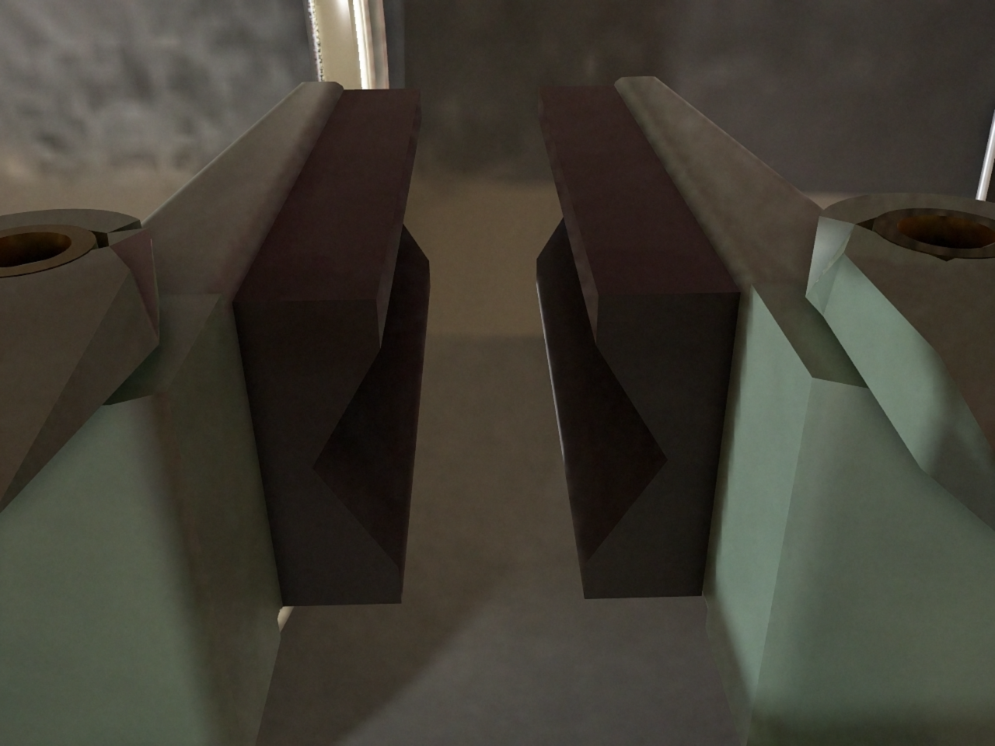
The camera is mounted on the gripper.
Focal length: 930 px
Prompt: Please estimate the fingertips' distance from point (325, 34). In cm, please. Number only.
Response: 10.3

